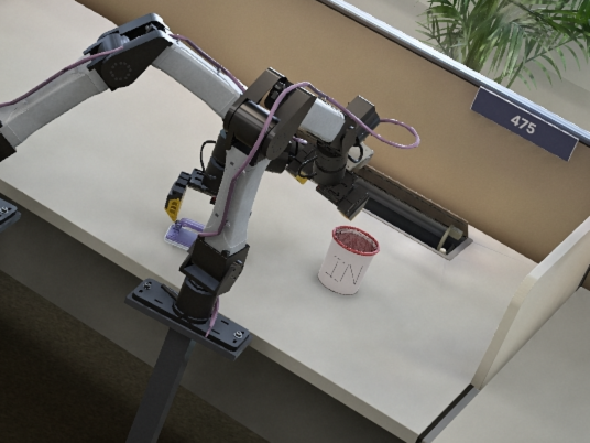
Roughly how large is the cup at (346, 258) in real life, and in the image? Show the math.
True size ≈ 12.7 cm
Opposite edges: (331, 290), (361, 230)
Size in the image = √((361 − 331)² + (290 − 230)²) = 67 px
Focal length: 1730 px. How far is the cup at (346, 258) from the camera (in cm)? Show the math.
Distance = focal length × true size / size in the image = 1730 × 12.7 / 67 = 327.9 cm
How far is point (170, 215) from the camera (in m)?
3.097
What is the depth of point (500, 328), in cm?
298.7
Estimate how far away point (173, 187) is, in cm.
306.3
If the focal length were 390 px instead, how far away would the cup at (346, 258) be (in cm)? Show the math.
Distance = focal length × true size / size in the image = 390 × 12.7 / 67 = 73.9 cm
